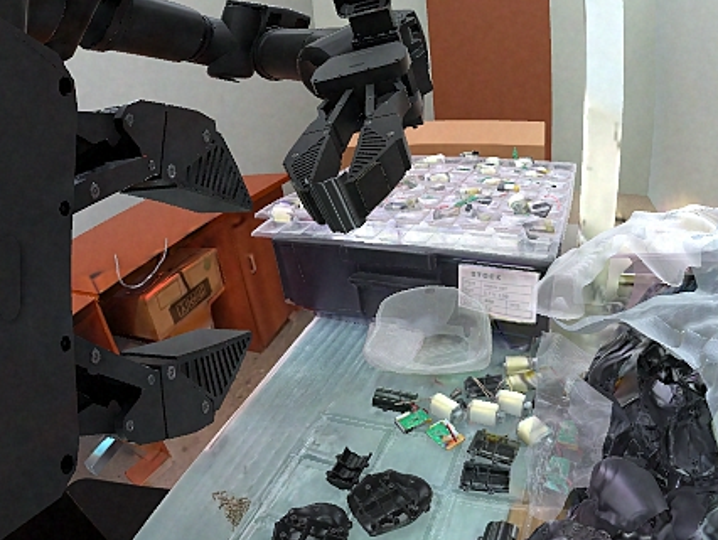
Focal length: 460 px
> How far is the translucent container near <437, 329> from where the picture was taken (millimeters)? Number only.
464
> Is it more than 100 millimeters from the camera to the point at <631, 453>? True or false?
true
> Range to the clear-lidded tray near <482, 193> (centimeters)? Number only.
56.3
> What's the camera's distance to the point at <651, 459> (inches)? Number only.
10.0
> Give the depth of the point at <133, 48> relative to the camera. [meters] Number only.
0.510
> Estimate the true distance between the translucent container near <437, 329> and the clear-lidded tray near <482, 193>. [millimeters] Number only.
202
